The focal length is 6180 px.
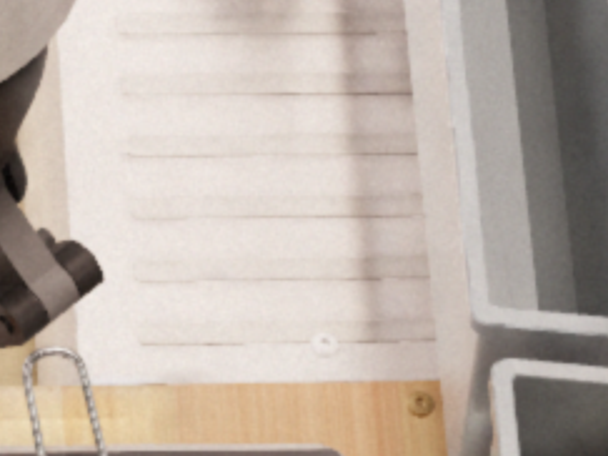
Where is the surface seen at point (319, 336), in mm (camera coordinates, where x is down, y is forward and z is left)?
(28, 1608, -4)

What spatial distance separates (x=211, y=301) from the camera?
161.0cm

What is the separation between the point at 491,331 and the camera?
143.9 centimetres

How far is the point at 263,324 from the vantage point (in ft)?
5.277

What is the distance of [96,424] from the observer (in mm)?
1523

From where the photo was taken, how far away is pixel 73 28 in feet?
5.385

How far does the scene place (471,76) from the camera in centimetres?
159.4

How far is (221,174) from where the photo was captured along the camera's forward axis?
5.339 ft

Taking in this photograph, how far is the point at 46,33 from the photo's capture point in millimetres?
1310

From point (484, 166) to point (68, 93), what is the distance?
12.0 centimetres

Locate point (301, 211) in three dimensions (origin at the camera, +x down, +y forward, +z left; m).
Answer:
(-0.004, 1.625, 0.001)

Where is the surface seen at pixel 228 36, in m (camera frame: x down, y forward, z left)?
(-0.051, 1.646, 0.020)

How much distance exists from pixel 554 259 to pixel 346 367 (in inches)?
3.34

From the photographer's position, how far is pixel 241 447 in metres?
1.583
